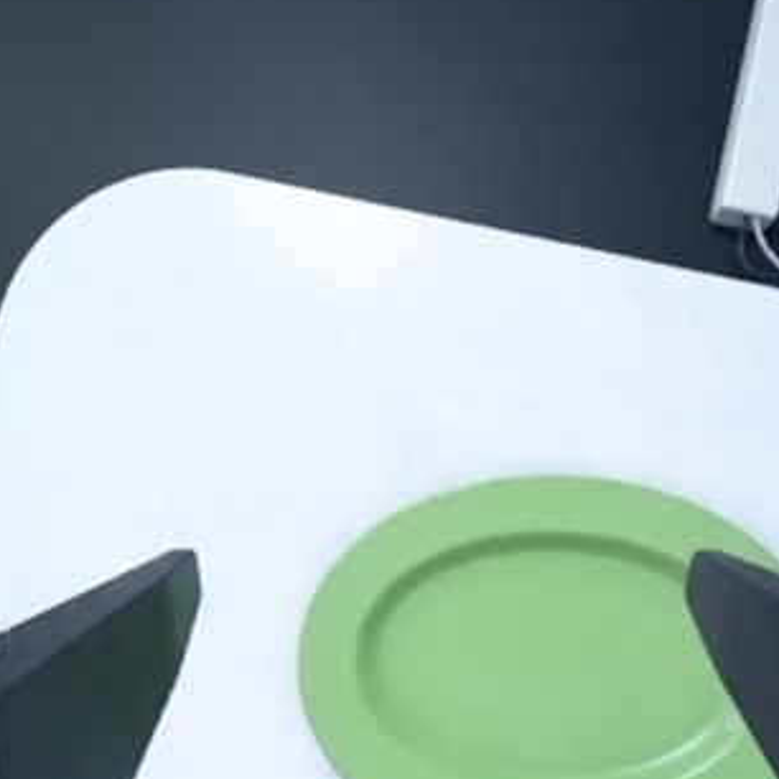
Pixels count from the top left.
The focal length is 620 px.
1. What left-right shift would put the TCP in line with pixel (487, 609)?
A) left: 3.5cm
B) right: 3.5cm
B
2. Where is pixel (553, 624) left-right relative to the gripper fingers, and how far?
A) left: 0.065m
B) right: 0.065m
B
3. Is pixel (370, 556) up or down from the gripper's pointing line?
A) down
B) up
A
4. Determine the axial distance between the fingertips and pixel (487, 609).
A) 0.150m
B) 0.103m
A
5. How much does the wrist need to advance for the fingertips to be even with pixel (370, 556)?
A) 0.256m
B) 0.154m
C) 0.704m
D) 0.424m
B
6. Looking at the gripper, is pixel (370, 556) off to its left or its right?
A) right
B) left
B
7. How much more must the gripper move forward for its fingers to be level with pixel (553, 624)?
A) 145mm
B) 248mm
A
